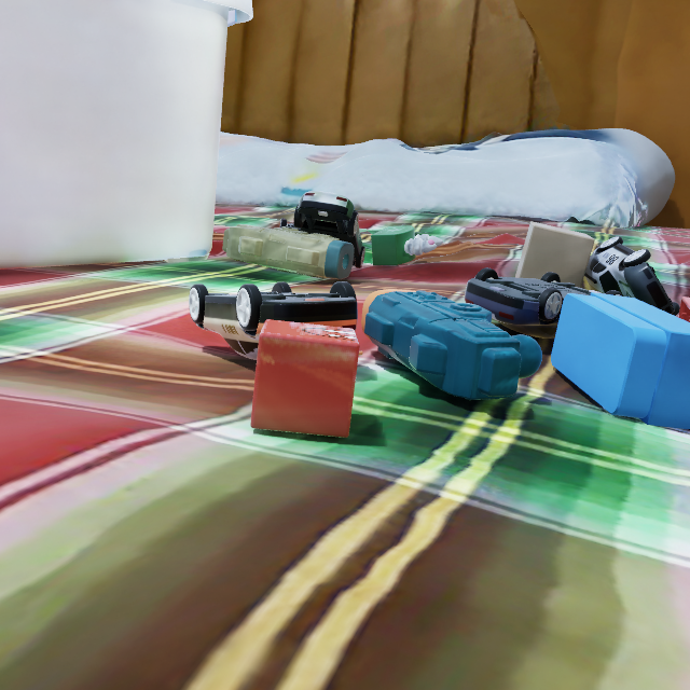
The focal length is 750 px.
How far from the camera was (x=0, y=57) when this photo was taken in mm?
285

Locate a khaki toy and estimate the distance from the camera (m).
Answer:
(327,260), 0.317 m

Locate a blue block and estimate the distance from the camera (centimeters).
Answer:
(644, 343), 16.4 centimeters

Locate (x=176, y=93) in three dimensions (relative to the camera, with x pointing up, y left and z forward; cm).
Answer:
(11.5, 7.7, 34.2)

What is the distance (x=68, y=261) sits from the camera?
327 mm

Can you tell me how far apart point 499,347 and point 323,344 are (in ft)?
0.148

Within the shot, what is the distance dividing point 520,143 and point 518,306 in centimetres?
70.7

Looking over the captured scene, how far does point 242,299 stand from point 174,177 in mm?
203

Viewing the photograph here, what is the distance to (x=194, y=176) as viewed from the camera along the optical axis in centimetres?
36.1

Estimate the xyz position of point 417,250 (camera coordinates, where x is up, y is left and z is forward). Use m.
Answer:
(0.051, -0.039, 0.402)

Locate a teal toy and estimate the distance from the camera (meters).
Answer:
[422,336], 0.167 meters

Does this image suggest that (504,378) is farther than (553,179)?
No

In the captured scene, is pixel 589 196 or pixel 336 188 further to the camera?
pixel 336 188

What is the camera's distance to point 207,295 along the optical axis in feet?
0.634

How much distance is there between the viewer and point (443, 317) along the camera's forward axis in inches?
6.67

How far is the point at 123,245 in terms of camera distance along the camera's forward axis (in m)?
0.344

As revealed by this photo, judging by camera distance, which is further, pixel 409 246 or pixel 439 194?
pixel 439 194

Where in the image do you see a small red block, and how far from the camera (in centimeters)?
(291, 392), 12.9 centimeters

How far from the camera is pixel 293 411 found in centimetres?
13.0

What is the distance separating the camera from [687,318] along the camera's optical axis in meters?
0.236

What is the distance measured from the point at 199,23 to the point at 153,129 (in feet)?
0.175
